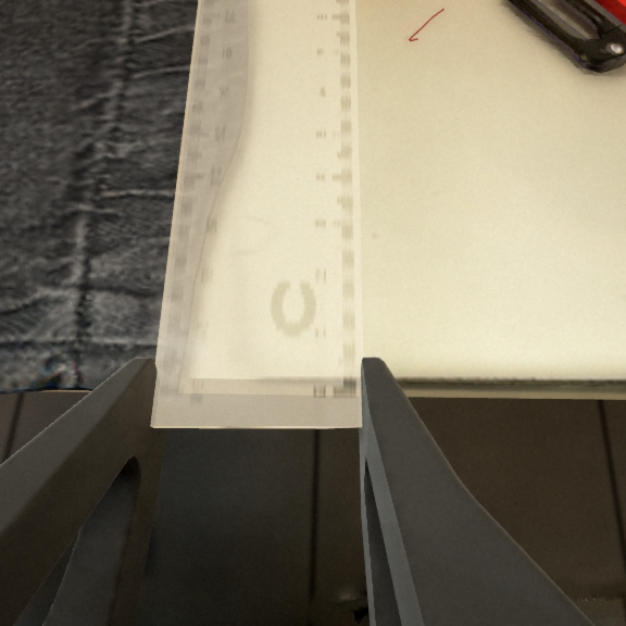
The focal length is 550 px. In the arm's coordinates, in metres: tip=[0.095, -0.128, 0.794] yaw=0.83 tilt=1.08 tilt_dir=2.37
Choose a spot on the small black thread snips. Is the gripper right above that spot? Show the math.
Small black thread snips: pixel (610, 28)
Going straight down, the gripper lands at: (293, 514)
Error right in the image ≈ 0.104 m
Error up in the image ≈ 0.129 m
Image right, in the arm's axes = (cos(yaw), sin(yaw)) = (cos(0.83), sin(0.83)) = (0.675, 0.738)
Image up, in the arm's axes = (-sin(yaw), cos(yaw)) = (-0.738, 0.675)
Move = error right × image right + error up × image up = 0.104 × (0.675, 0.738) + 0.129 × (-0.738, 0.675) = (-0.025, 0.164) m
New position = tip + move = (0.095, -0.128) + (-0.025, 0.164) = (0.070, 0.036) m
Distance to move = √((-0.025)² + 0.164²) = 0.166 m
Lined up (within 0.02 m)? 0.166 ≥ 0.02, so no
